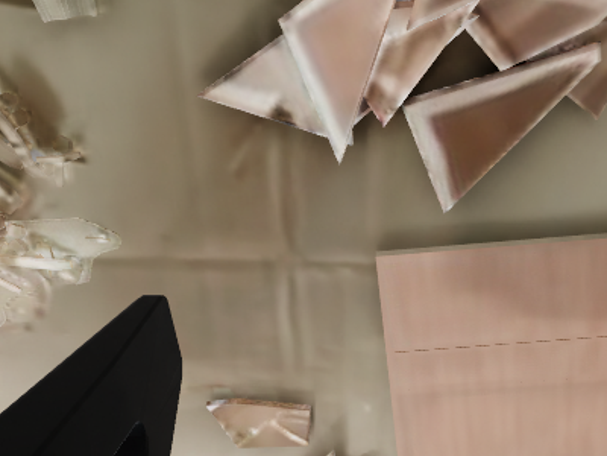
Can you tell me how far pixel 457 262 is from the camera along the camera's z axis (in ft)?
0.72

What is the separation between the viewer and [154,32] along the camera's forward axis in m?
0.20

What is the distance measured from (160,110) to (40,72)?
3.2cm

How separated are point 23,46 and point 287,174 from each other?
0.08 metres

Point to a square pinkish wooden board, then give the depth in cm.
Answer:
(459,306), 22.9 cm

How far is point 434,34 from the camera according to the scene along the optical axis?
0.577ft

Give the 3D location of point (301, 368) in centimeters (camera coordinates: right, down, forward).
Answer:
(0.0, 4.6, 25.5)

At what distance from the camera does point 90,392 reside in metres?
0.07

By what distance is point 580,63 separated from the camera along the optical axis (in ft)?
0.58

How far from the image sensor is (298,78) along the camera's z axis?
19.0cm

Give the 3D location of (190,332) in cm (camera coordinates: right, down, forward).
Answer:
(-3.5, 3.3, 25.2)

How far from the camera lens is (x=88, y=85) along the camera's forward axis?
209 millimetres

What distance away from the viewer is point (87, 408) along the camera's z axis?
0.242ft
